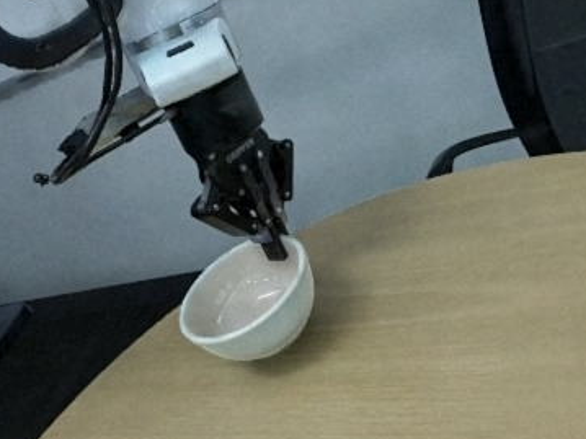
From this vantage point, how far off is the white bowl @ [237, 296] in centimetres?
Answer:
~63.1 centimeters.
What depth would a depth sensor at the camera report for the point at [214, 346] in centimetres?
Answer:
~53.2 centimeters.
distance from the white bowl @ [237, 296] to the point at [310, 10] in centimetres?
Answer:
~86.8 centimeters.
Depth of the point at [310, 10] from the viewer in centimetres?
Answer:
~133.1 centimeters.
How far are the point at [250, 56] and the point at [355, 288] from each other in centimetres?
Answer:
~96.2 centimeters.
